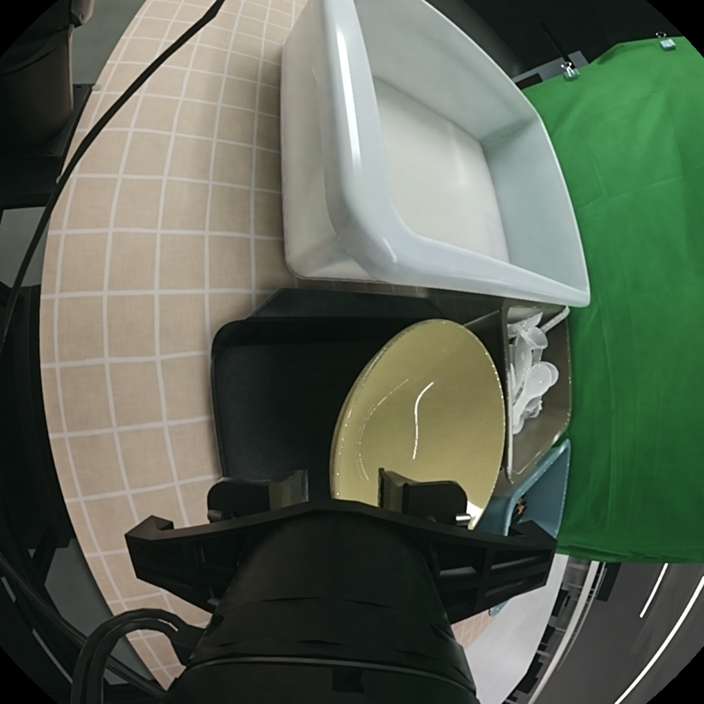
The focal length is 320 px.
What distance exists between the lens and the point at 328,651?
0.029 meters

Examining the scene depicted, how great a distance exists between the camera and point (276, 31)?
0.247 m

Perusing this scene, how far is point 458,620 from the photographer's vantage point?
0.240ft

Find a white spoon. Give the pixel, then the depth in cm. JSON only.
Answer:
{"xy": [536, 342], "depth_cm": 45.8}

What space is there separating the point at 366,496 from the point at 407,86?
55.4 cm

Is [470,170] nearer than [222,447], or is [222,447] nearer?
[222,447]

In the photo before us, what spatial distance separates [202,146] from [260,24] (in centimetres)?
24.1

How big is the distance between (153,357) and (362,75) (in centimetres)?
22.2

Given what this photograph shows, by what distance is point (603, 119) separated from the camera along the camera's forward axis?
34.1 cm

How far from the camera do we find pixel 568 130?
406 millimetres

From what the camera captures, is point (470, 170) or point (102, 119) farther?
point (470, 170)

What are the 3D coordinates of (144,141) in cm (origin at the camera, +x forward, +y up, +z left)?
(17.8, 17.2, 17.0)

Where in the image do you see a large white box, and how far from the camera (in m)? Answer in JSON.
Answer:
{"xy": [364, 87], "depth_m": 0.126}

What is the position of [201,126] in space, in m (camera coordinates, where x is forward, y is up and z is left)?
(0.208, 0.199, 0.133)

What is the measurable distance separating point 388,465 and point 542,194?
1.713ft

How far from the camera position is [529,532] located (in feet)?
0.276

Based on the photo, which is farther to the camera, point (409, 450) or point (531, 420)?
point (531, 420)

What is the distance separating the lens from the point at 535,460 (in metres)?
0.362

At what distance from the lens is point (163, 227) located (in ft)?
0.641
